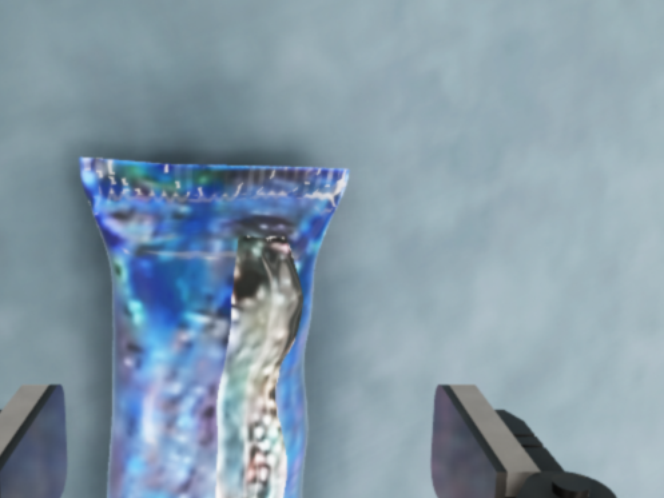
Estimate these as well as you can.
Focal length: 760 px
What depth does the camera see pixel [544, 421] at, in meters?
0.224 m.
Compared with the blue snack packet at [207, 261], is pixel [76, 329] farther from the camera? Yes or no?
Yes.
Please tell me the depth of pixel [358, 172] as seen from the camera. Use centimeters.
20.4 cm.
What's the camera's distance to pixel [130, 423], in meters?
0.180 m.
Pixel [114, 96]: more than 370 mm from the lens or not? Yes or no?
No.
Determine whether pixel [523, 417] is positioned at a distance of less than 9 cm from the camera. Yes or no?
No.
